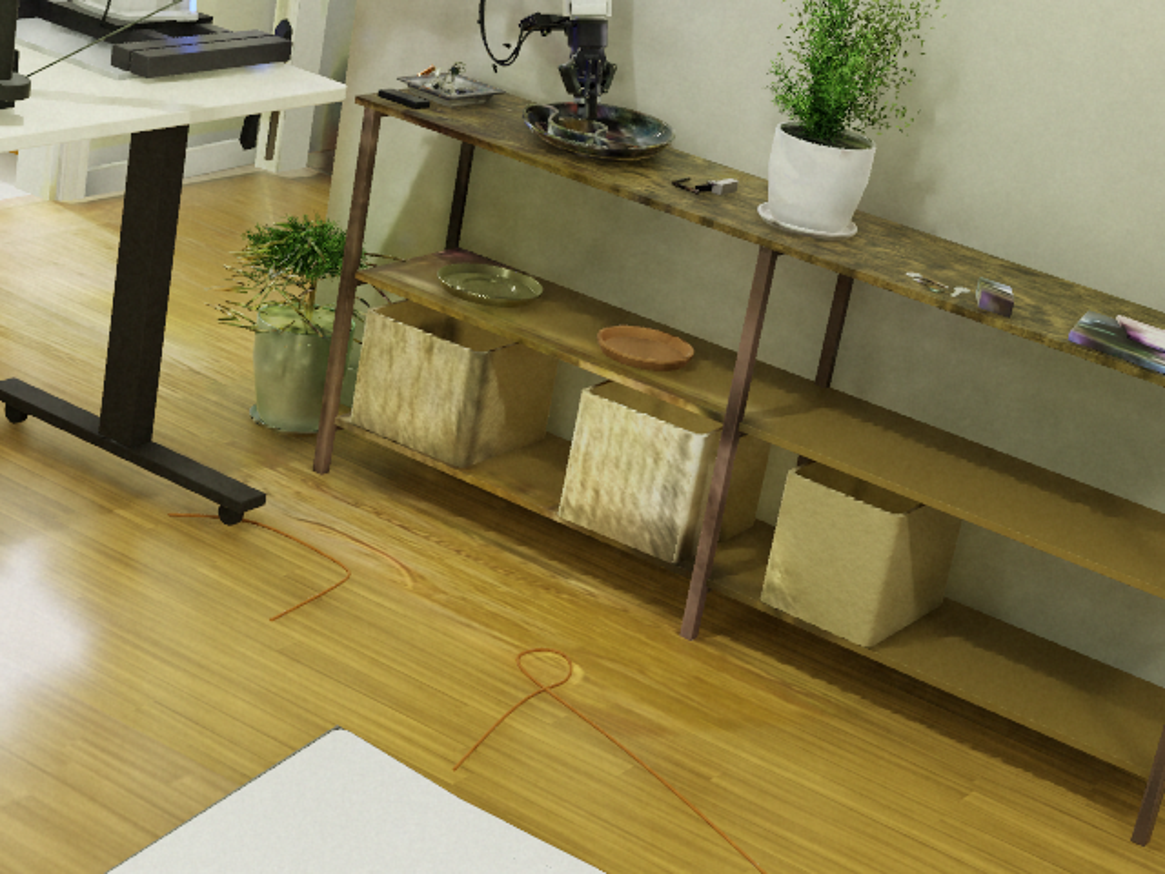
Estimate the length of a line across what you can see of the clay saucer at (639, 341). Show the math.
True span ≈ 17.7 cm
Edge pixels: (597, 340), (693, 356)
Span in the image = √((693 − 597)² + (356 − 340)²) = 97 px
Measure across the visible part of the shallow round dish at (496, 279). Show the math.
True span ≈ 20.3 cm
Edge pixels: (437, 276), (542, 294)
Span in the image = √((542 − 437)² + (294 − 276)²) = 107 px
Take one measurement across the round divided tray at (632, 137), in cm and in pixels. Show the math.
True span ≈ 26.8 cm
Edge pixels: (524, 121), (671, 142)
Span in the image = √((671 − 524)² + (142 − 121)²) = 148 px
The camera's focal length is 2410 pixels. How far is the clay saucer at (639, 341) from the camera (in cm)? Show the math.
Distance from the camera = focal length × true span / span in the image = 2410 × 17.7 / 97 = 439.8 cm
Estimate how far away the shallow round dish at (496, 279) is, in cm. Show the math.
Distance from the camera = focal length × true span / span in the image = 2410 × 20.3 / 107 = 457.2 cm
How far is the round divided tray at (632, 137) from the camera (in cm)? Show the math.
Distance from the camera = focal length × true span / span in the image = 2410 × 26.8 / 148 = 436.4 cm
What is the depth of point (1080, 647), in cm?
424.4
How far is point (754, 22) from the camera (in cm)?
435.5
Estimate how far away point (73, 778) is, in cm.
350.0
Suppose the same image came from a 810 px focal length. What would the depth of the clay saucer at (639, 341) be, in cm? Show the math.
Distance from the camera = focal length × true span / span in the image = 810 × 17.7 / 97 = 147.8 cm
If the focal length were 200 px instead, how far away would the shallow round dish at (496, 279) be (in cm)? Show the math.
Distance from the camera = focal length × true span / span in the image = 200 × 20.3 / 107 = 37.9 cm
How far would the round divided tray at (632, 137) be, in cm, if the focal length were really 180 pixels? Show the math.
Distance from the camera = focal length × true span / span in the image = 180 × 26.8 / 148 = 32.6 cm
